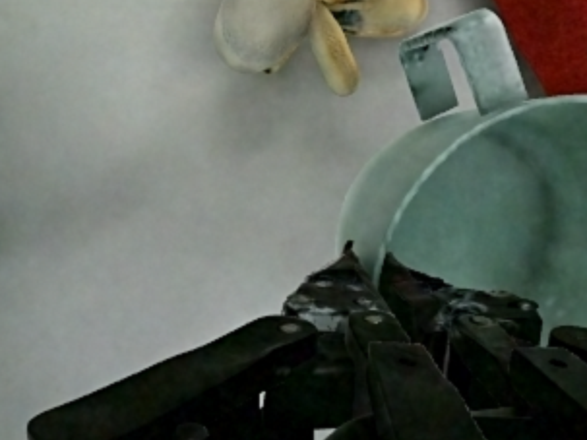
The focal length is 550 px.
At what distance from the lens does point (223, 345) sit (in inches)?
4.00

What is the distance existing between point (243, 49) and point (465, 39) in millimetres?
121

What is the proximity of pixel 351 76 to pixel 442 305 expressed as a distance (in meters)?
0.169

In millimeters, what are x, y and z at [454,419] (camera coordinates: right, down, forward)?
(20, 25, 69)

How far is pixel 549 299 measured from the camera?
0.869ft

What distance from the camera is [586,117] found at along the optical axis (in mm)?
197

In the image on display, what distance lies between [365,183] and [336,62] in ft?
0.302

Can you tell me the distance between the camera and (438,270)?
266 mm

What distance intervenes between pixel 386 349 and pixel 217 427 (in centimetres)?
3.4

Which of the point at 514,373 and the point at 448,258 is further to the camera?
the point at 448,258

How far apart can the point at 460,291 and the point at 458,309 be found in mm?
13

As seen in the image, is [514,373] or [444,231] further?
[444,231]

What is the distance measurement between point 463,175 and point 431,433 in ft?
0.681

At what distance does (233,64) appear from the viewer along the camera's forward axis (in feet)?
0.879

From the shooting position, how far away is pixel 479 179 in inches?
10.25

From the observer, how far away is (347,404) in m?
0.109

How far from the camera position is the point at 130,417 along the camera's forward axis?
0.074 metres

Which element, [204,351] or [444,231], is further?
[444,231]

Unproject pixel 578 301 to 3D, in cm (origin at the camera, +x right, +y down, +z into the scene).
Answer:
(12.8, 3.7, 25.2)

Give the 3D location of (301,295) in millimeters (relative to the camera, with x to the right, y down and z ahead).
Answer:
(2, 18, 134)

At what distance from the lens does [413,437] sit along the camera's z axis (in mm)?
65
